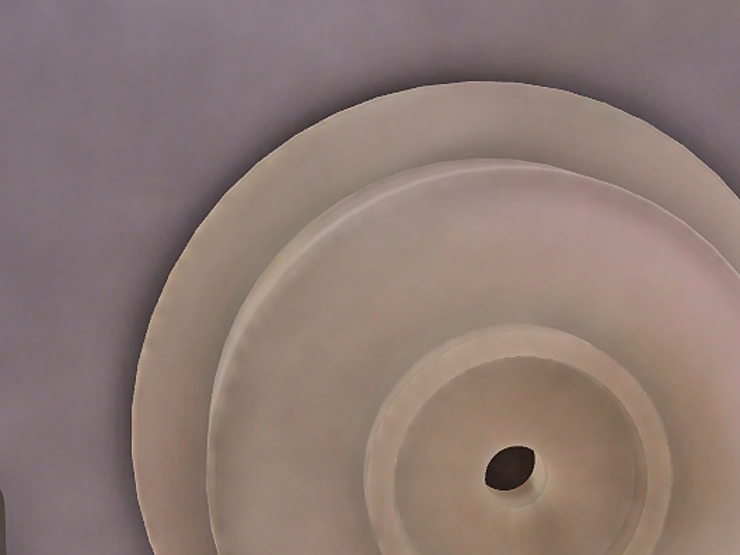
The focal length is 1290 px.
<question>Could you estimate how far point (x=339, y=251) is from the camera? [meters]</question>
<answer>0.115</answer>
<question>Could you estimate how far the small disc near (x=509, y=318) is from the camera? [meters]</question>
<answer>0.117</answer>
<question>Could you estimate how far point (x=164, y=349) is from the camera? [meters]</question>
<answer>0.130</answer>
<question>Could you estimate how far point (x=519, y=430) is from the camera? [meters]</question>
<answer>0.116</answer>
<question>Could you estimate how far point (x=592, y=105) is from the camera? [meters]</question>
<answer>0.130</answer>
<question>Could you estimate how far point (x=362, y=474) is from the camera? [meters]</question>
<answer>0.117</answer>
